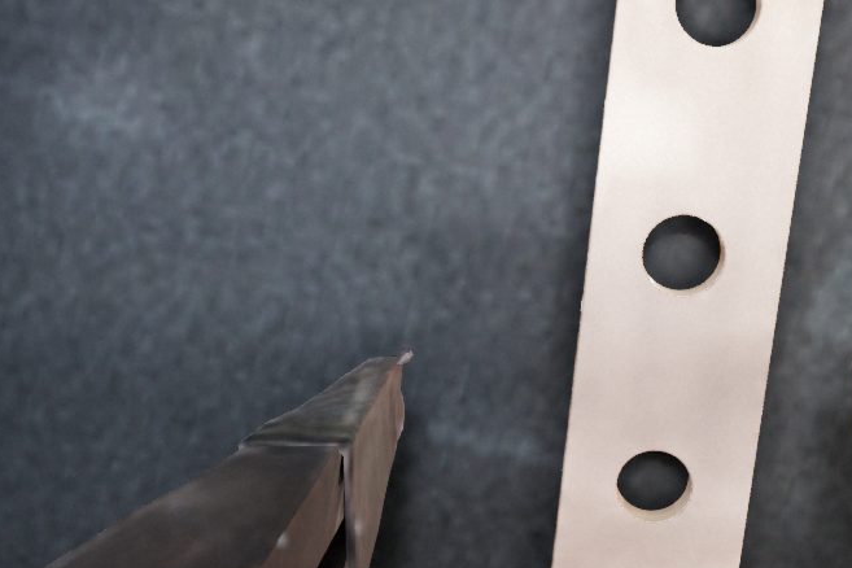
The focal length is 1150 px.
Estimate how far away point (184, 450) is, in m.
0.177
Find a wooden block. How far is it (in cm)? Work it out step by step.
Position in the image: (717, 116)
Edges: (590, 231), (785, 254)
Size in the image = sqrt((785 - 590)^2 + (254 - 231)^2) = 196 px
Physical size: about 2.8 cm
Depth = focal length * physical size / size in the image = 1150 * 2.8 / 196 = 16.4 cm
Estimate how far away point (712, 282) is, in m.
0.168
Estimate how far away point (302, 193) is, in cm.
17.1
